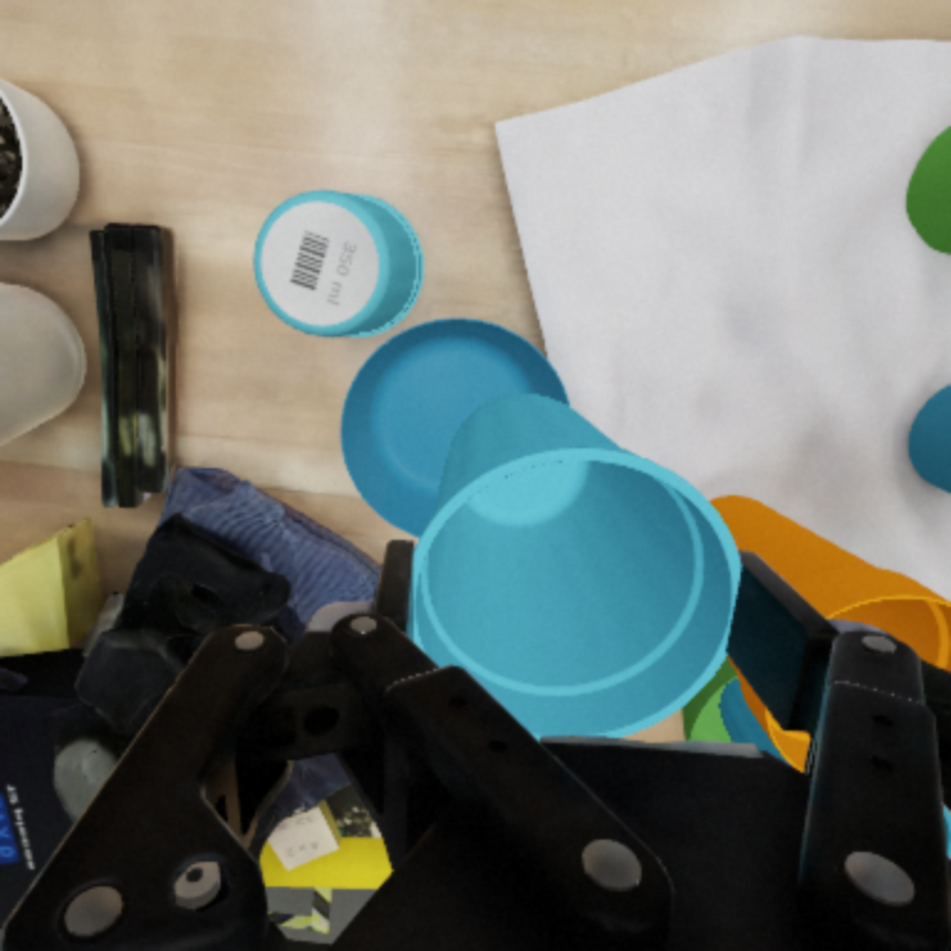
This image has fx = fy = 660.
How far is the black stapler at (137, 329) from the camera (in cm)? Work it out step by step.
Real size ~ 15.8 cm
Opposite edges: (132, 222), (145, 502)
Size in pixels = sqrt((145 - 132)**2 + (502 - 222)**2) = 280 px
Depth = focal length * real size / size in pixels = 660 * 15.8 / 280 = 37.2 cm
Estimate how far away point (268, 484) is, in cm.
40.4
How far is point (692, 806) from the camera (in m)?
0.080
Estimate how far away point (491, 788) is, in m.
0.073
